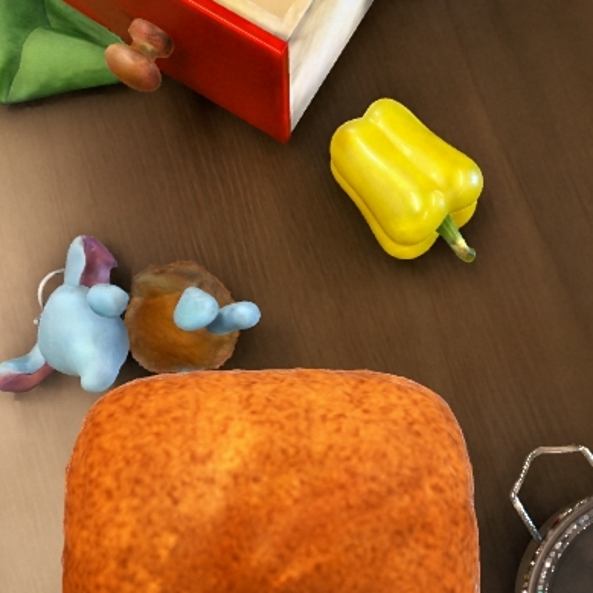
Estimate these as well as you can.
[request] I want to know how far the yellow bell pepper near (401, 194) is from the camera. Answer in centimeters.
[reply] 30.4
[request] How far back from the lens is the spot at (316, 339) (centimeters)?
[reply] 33.7
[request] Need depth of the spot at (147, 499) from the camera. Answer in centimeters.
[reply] 16.7
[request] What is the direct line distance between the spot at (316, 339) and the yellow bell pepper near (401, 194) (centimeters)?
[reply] 7.3
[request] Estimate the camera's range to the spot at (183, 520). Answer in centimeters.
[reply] 16.6
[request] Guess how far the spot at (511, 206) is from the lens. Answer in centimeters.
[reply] 35.0
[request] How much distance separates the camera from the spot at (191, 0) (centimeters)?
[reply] 26.0
